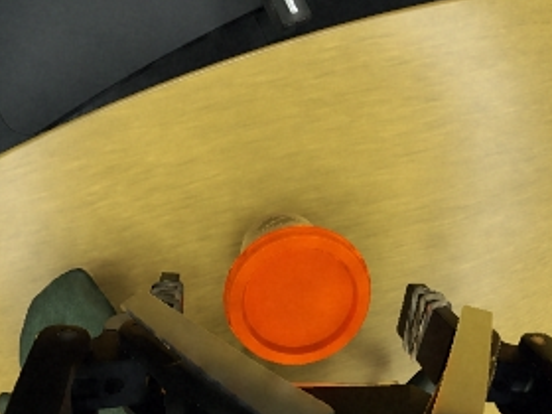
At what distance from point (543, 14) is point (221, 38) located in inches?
40.03

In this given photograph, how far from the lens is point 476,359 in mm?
93

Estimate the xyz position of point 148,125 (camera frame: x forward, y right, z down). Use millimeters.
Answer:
(180, -53, -35)

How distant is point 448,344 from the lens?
0.422 feet

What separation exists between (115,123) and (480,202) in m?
0.17

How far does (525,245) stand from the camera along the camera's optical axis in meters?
0.21

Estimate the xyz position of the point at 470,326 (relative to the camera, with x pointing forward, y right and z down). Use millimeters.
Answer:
(108, 53, 31)

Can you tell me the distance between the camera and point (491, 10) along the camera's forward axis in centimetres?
18.4

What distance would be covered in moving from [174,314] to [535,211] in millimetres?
200

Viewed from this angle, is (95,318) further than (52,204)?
No

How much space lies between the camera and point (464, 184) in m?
0.20

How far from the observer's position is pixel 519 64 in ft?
0.63

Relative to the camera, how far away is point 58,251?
188 mm

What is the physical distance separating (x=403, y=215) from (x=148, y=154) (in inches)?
4.66

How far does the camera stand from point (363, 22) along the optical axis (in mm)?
180

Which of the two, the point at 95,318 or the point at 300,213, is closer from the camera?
the point at 95,318

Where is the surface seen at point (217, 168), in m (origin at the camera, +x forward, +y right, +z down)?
(0.188, -0.025, -0.017)

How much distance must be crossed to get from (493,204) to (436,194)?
3.5 centimetres

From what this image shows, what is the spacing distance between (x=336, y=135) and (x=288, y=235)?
68mm

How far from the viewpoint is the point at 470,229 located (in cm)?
20.9
